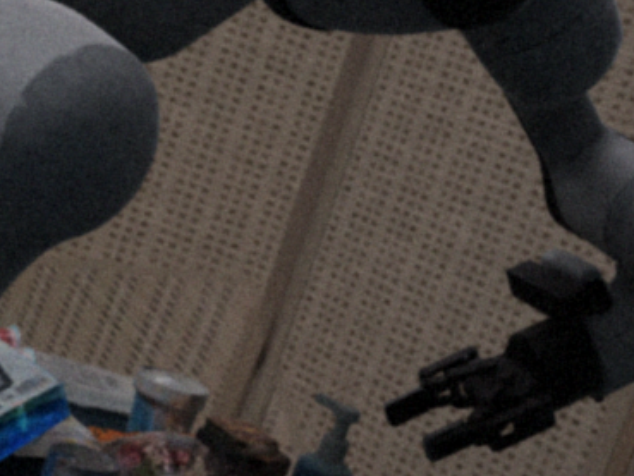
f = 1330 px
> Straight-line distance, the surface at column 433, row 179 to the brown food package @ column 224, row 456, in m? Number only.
0.99
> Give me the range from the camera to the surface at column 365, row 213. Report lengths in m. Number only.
2.09
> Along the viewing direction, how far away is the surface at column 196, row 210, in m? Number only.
2.15
